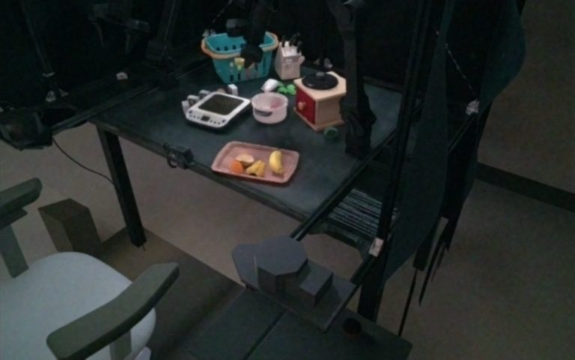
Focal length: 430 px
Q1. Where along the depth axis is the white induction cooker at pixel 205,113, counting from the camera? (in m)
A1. 1.37m.

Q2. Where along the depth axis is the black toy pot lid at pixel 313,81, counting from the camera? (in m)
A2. 1.34m.

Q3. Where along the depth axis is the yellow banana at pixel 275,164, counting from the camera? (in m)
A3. 1.16m.

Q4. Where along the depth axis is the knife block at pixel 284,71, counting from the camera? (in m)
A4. 1.61m.

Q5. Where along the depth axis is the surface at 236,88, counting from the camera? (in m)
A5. 1.51m.

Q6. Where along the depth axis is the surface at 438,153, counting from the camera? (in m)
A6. 0.63m.

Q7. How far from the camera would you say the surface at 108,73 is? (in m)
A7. 1.66m.

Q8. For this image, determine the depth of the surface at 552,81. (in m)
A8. 1.96m.

